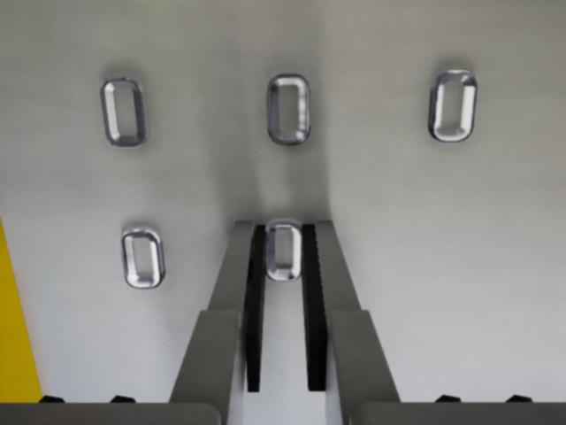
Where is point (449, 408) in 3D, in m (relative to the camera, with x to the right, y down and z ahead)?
(0.018, 0.021, 0.065)

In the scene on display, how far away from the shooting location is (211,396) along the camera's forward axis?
0.08m

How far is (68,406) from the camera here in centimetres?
6.6

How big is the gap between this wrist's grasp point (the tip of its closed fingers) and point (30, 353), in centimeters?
7.2

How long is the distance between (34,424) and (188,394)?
21 mm

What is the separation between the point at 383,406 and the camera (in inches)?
2.58

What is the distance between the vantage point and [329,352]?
96mm

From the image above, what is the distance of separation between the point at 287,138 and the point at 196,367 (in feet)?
0.20

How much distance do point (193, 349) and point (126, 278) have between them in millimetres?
61

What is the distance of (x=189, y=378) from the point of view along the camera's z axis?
0.08 m

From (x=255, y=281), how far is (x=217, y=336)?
0.086 ft

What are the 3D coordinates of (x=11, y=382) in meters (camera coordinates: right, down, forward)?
(-0.071, 0.045, 0.160)

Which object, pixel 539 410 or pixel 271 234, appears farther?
pixel 271 234

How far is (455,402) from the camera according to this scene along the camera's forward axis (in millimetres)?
66

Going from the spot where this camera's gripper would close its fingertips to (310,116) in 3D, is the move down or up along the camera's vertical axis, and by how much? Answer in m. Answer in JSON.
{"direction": "up", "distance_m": 0.029}

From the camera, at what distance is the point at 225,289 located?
11.3cm

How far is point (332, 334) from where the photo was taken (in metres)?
0.09

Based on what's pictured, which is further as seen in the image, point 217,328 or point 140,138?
point 140,138

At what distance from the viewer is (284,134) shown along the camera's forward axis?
132 mm

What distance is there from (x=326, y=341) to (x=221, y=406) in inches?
1.11

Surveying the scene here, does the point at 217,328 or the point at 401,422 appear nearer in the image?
the point at 401,422

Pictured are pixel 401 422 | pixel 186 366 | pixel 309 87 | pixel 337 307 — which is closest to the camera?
pixel 401 422

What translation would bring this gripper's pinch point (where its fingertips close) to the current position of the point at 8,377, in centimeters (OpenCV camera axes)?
(-7.2, 3.5, 1.5)

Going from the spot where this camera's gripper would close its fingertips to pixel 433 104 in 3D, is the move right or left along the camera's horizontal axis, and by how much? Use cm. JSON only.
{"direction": "right", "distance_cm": 3.2}

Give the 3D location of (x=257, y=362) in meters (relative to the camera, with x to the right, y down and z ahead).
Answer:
(-0.004, 0.025, 0.103)

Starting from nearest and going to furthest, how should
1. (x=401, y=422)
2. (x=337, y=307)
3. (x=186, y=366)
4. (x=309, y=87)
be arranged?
(x=401, y=422) → (x=186, y=366) → (x=337, y=307) → (x=309, y=87)

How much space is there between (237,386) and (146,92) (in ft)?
0.22
